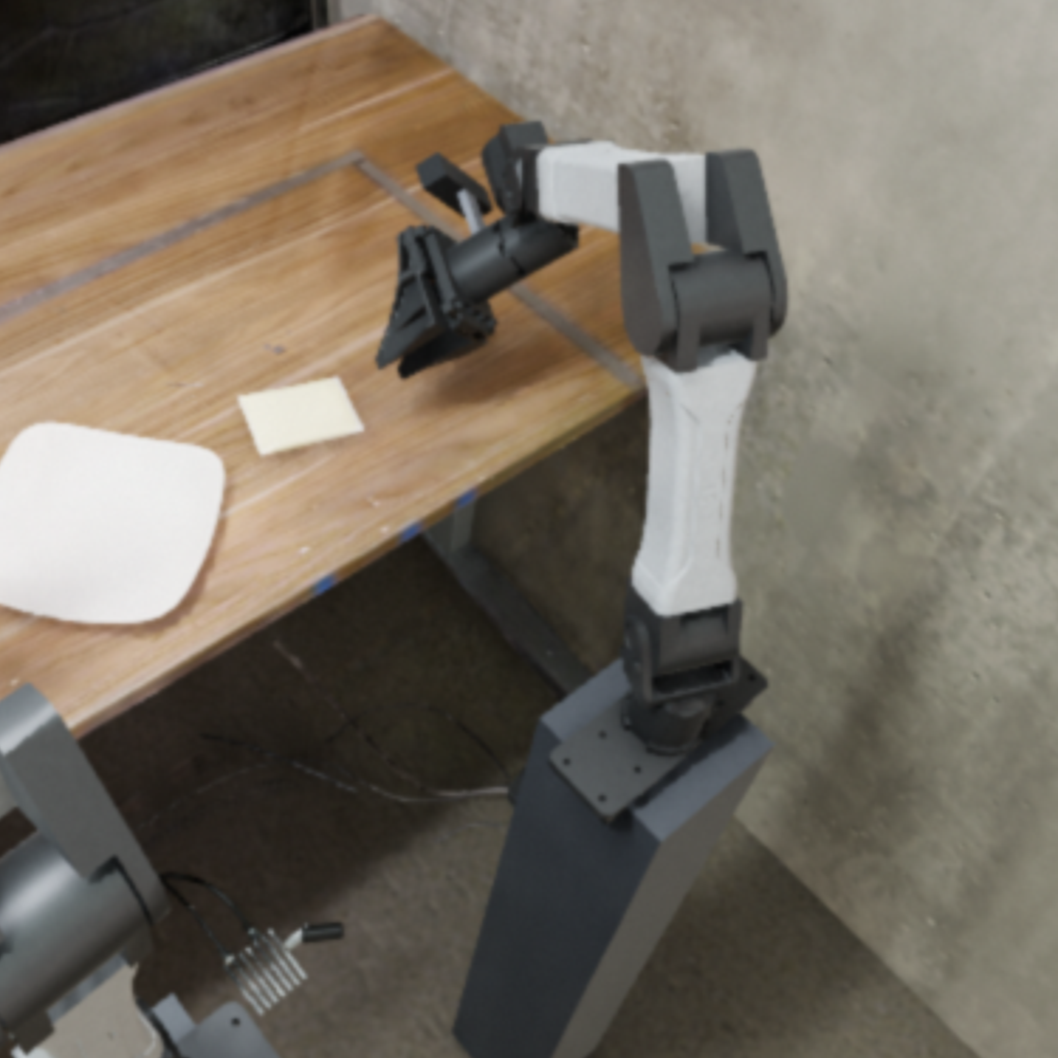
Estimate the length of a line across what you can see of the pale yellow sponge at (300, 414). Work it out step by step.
True span ≈ 10.3 cm
Edge pixels: (248, 427), (349, 403)
Span in pixels = √((349 − 248)² + (427 − 403)²) = 104 px
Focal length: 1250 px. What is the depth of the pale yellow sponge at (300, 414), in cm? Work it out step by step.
Distance from the camera = focal length × true span / span in pixels = 1250 × 10.3 / 104 = 123.8 cm
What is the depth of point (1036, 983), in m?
1.574
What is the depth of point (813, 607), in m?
1.580
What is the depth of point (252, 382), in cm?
126.5
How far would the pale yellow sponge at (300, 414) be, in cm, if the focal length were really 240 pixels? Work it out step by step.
Distance from the camera = focal length × true span / span in pixels = 240 × 10.3 / 104 = 23.8 cm
